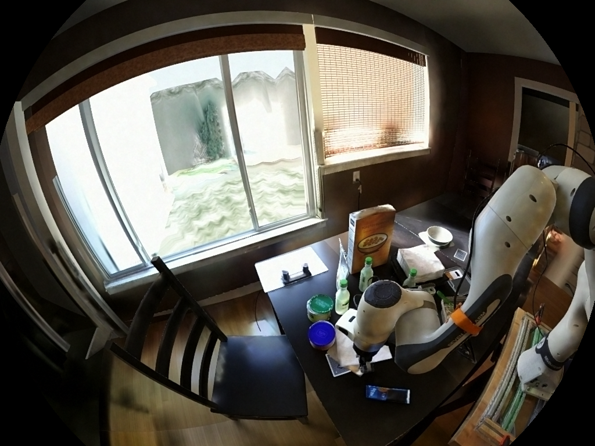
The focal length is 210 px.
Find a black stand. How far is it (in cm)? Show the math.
Location: (306, 258)
Endpoints: (259, 278), (319, 258)
Size in the image = √((319 − 259)² + (278 − 258)²) = 63 px
True size ≈ 30.0 cm
Distance from the camera = focal length × true size / size in the image = 210 × 30.0 / 63 = 100.0 cm
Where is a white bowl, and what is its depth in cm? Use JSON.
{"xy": [440, 237], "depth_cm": 101.8}
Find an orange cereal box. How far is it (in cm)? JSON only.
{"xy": [372, 227], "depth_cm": 80.1}
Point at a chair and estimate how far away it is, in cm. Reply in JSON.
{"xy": [264, 364], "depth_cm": 81.3}
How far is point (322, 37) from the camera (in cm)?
107.7
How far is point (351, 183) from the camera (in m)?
1.732
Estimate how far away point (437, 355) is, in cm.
25.0
